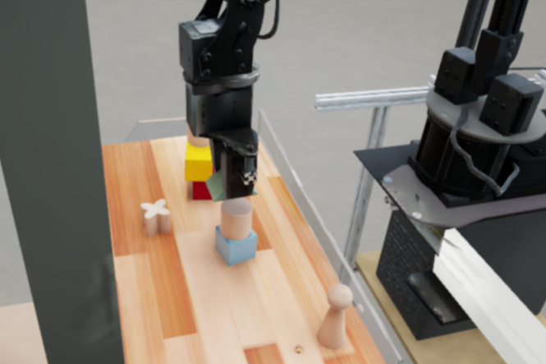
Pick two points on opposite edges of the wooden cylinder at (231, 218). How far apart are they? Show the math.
Physical span: about 2.9 cm
Edges: (220, 218), (252, 219)
Span in the image = sqrt((252 - 220)^2 + (219 - 218)^2) = 32 px
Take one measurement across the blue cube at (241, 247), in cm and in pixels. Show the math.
Physical span: about 4.0 cm
Edges: (215, 245), (256, 249)
Span in the image = sqrt((256 - 215)^2 + (249 - 245)^2) = 41 px
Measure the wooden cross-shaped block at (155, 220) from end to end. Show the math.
Physical span: about 2.8 cm
Edges: (152, 204), (158, 231)
Span in the image = sqrt((158 - 152)^2 + (231 - 204)^2) = 28 px
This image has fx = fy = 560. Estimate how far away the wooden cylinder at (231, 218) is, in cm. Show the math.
Distance from the camera = focal length * physical span / span in the image = 560 * 2.9 / 32 = 50.8 cm
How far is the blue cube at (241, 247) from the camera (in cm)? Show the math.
Distance from the camera = focal length * physical span / span in the image = 560 * 4.0 / 41 = 54.6 cm
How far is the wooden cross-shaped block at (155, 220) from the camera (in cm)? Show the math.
Distance from the camera = focal length * physical span / span in the image = 560 * 2.8 / 28 = 56.0 cm
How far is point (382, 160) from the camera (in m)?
0.663
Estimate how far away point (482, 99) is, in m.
0.601
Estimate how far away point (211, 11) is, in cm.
41.1
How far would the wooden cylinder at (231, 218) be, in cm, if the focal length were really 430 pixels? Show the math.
Distance from the camera = focal length * physical span / span in the image = 430 * 2.9 / 32 = 39.0 cm
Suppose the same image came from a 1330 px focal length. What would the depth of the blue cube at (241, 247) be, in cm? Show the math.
Distance from the camera = focal length * physical span / span in the image = 1330 * 4.0 / 41 = 129.8 cm
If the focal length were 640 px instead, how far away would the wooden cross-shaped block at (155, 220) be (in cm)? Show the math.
Distance from the camera = focal length * physical span / span in the image = 640 * 2.8 / 28 = 64.0 cm
